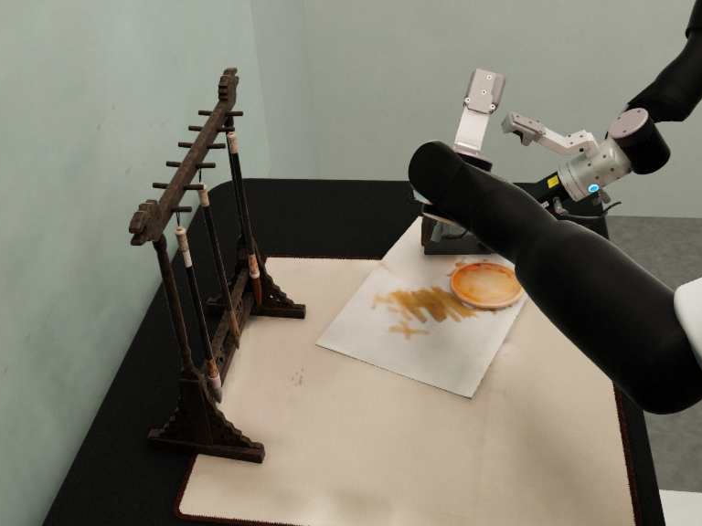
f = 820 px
pixel (x=413, y=134) distance from lens - 253.3 cm
depth diff the orange dish @ (x=477, y=278) - the black hanging brush @ (x=231, y=316) - 21.4 cm
deeper object, the white paper @ (x=407, y=329) vs the dark brown wooden brush rack @ (x=200, y=407) - the white paper
depth to pixel (x=361, y=377) - 107.3 cm
